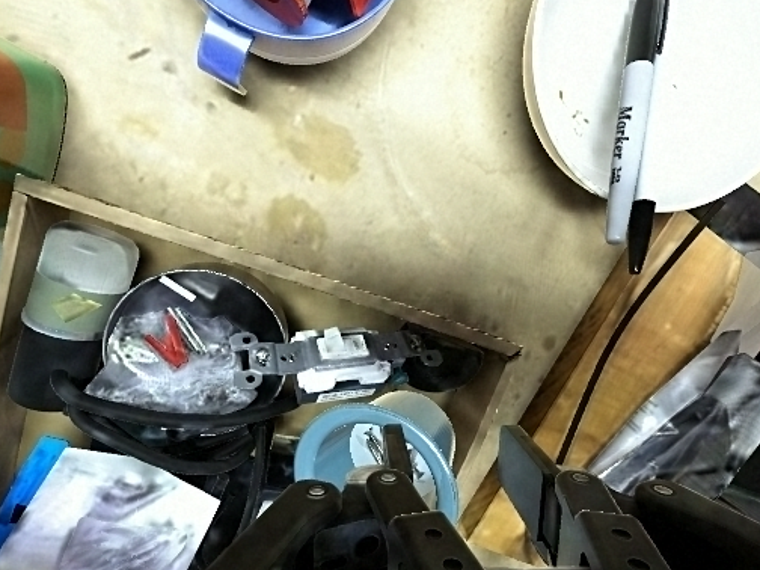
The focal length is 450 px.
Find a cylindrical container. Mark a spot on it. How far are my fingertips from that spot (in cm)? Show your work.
Where the fingertips would meet: at (449, 448), depth ≈ 16.4 cm
Cylindrical container: at (64, 338), depth ≈ 19.8 cm
Forward = object depth − fingertip depth = 19.8 − 16.4 = 3.4 cm
Right of the fingertips ≈ -16.4 cm
Down from the fingertips ≈ -3.9 cm
Distance = √(forward² + right² + down²) = √(3.4² + (-16.4)² + (-3.9)²) = 17.2 cm
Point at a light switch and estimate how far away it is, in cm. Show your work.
Location: (324, 370)
Opposite edges: (247, 370), (441, 357)
Apparent span = √((441 − 247)² + (370 − 357)²) = 194 px
Actual span ≈ 9.8 cm
Distance = focal length × actual span / apparent span = 450 × 9.8 / 194 = 22.7 cm
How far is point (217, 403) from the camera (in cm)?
21.4
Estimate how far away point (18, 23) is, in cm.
19.8
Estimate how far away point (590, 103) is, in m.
0.235
